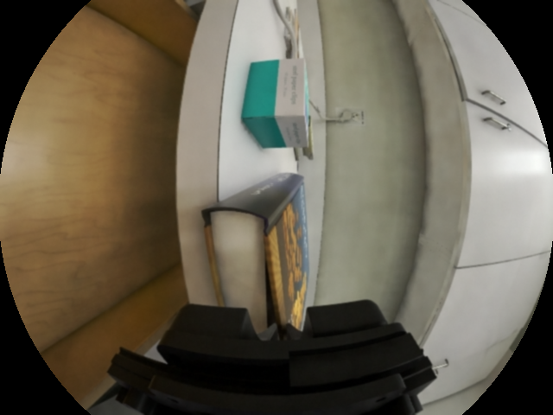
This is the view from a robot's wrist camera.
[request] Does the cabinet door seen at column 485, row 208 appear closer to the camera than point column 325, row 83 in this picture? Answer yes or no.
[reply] yes
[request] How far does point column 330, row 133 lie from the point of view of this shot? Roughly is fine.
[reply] 66 cm
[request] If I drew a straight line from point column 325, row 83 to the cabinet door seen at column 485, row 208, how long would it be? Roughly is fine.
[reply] 70 cm
